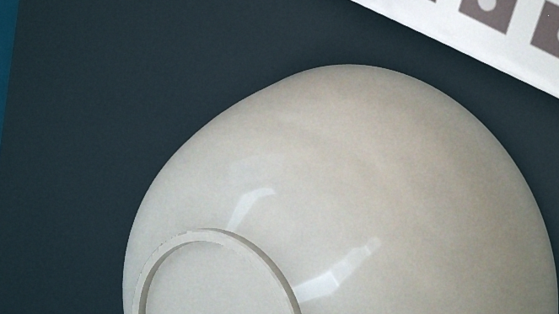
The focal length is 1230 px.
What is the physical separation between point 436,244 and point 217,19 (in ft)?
0.359

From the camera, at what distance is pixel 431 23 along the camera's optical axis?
29.5cm

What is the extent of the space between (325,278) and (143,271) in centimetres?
4.8

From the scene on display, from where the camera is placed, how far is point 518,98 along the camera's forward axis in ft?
0.990

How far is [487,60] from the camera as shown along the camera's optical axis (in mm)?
288

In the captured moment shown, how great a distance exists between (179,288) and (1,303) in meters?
0.152

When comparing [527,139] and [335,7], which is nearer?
[527,139]

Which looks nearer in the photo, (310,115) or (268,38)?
(310,115)

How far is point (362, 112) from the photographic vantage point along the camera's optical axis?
29.6 cm

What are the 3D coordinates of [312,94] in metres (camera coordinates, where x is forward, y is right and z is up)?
(0.305, 0.008, 0.016)

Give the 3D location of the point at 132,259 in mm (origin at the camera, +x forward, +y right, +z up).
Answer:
(308, -37, -26)

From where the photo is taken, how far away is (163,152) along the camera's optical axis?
1.219ft

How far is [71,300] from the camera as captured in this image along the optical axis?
0.403 m

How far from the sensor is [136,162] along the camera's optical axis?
37.9 centimetres

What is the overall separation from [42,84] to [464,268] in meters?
0.175

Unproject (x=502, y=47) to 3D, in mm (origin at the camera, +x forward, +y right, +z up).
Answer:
(285, 52, 25)

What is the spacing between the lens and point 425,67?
1.035 ft

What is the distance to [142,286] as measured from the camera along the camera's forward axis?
29.5cm

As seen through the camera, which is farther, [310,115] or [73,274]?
[73,274]

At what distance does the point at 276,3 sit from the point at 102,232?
10.1cm

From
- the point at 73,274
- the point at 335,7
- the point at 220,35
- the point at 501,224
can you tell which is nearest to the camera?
the point at 501,224

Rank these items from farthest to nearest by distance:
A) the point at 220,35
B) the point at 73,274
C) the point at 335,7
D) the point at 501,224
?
1. the point at 73,274
2. the point at 220,35
3. the point at 335,7
4. the point at 501,224

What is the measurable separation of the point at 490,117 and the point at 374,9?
40 millimetres
